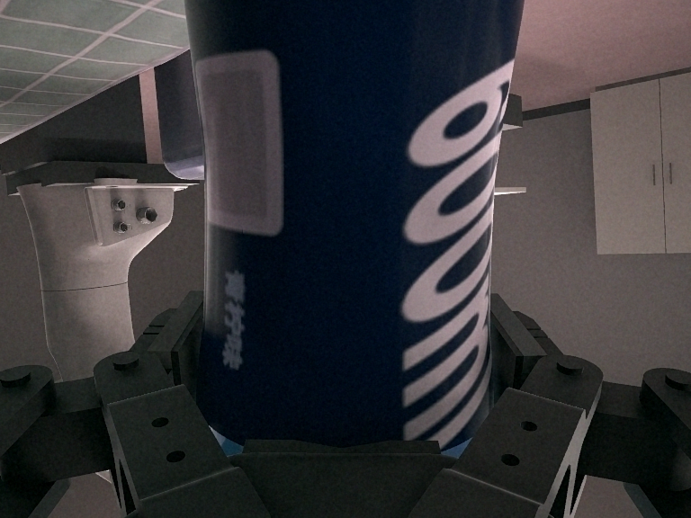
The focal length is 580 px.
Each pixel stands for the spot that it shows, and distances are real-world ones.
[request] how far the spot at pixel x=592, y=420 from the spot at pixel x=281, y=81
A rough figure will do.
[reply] The spot at pixel x=592, y=420 and the spot at pixel x=281, y=81 sit about 8 cm from each other.
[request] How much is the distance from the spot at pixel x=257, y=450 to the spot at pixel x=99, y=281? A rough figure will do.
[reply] The distance from the spot at pixel x=257, y=450 to the spot at pixel x=99, y=281 is 74 cm.
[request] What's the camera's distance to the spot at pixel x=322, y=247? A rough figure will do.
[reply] From the viewpoint of this photo, the spot at pixel x=322, y=247 is 10 cm away.
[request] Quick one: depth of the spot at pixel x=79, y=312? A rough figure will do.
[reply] The camera sees the spot at pixel x=79, y=312 at a depth of 75 cm.
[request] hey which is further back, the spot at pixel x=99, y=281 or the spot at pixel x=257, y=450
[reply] Comparing how far the spot at pixel x=99, y=281 and the spot at pixel x=257, y=450 are from the camera, the farther is the spot at pixel x=99, y=281.
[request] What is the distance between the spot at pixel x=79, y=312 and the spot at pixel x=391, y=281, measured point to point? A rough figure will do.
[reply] The distance separating the spot at pixel x=79, y=312 and the spot at pixel x=391, y=281 is roughly 74 cm.
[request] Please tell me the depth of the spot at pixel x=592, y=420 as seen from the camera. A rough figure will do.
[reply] Measured from the camera, the spot at pixel x=592, y=420 is 11 cm away.
